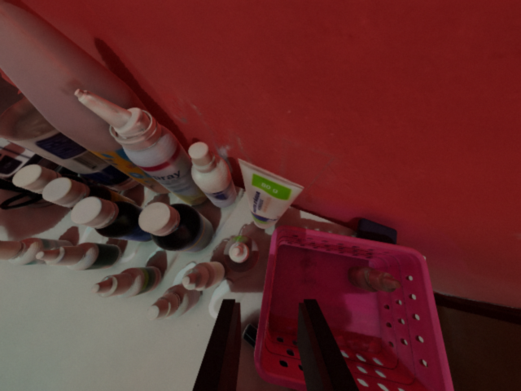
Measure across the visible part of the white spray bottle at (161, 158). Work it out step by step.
Real size ≈ 4.4 cm
Edge pixels: (148, 174), (177, 140)
Size in the image = √((177 − 148)² + (174 − 140)²) = 45 px
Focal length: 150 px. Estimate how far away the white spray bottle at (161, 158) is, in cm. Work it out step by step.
Distance from the camera = focal length × real size / size in the image = 150 × 4.4 / 45 = 14.7 cm
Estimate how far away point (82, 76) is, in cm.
11.1
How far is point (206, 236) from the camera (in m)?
0.192
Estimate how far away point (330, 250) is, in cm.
20.3
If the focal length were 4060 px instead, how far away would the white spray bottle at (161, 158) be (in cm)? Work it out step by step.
Distance from the camera = focal length × real size / size in the image = 4060 × 4.4 / 45 = 397.0 cm
